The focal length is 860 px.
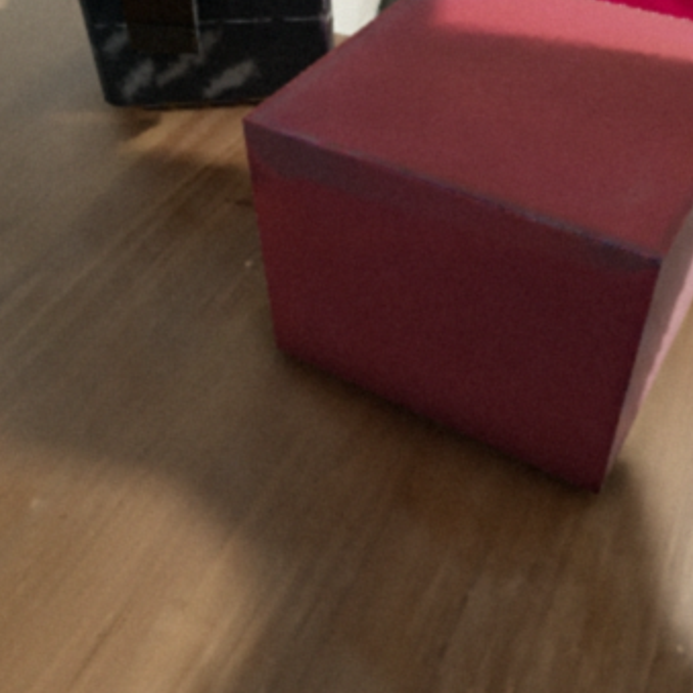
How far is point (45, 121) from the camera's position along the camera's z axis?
0.380 meters

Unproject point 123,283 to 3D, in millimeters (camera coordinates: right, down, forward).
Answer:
(-78, -23, 305)

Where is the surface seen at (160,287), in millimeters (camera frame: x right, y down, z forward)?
(-65, -21, 303)

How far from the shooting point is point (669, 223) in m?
0.182

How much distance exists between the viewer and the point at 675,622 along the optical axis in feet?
0.697

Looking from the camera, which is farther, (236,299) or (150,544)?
(236,299)

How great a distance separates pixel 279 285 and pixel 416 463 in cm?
6.6

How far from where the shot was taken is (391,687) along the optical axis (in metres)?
0.205

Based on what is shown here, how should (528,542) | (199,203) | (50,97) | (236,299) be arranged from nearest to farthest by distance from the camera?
(528,542) < (236,299) < (199,203) < (50,97)

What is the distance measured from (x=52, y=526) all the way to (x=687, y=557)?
0.555ft

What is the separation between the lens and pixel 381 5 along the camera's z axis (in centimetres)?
107.9

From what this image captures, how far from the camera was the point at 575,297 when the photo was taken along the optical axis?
19.5cm

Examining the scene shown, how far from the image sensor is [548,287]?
19.7cm

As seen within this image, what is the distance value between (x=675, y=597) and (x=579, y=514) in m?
0.032

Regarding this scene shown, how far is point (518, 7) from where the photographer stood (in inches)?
10.08

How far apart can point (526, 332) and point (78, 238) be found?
0.612ft

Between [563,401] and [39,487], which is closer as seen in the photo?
[563,401]
